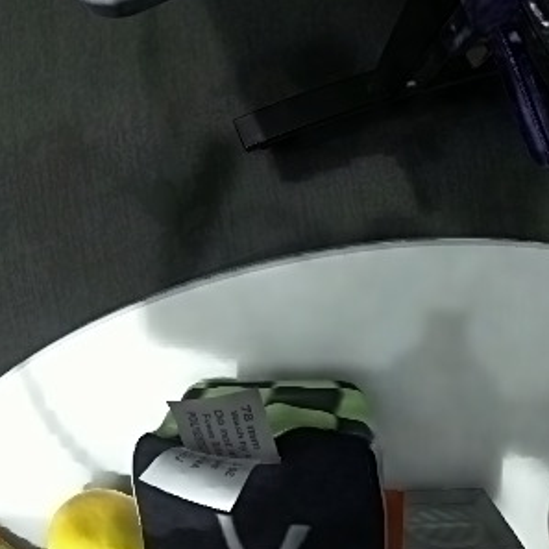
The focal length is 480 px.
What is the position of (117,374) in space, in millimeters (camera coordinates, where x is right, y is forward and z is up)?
(-70, 204, -43)

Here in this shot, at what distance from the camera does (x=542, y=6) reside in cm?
18.0

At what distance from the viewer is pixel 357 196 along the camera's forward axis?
92.0 centimetres

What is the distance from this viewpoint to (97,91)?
0.930 meters

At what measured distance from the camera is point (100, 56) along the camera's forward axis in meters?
0.925

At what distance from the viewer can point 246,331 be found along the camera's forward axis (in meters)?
0.200

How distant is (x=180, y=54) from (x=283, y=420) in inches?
36.99

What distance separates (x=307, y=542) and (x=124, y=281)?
2.921ft

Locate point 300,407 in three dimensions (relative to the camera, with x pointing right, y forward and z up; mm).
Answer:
(9, 158, -45)

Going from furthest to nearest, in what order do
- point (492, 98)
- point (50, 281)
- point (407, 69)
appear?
point (50, 281) → point (492, 98) → point (407, 69)

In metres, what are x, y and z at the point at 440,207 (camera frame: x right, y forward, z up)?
(0.325, 0.914, 0.138)

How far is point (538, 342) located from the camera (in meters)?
0.194

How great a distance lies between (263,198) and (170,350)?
0.749 m

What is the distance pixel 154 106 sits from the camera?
927 millimetres

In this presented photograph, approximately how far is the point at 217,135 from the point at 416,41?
463mm

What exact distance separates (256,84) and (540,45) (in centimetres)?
79.6

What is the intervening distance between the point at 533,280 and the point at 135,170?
867 mm

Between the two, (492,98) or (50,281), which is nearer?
(492,98)

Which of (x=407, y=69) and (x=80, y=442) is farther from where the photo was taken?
(x=407, y=69)

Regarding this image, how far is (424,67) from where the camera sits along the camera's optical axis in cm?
34.4

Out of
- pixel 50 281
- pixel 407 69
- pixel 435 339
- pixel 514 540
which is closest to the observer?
pixel 514 540

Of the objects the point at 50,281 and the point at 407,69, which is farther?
the point at 50,281

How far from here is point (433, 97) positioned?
2.952 feet
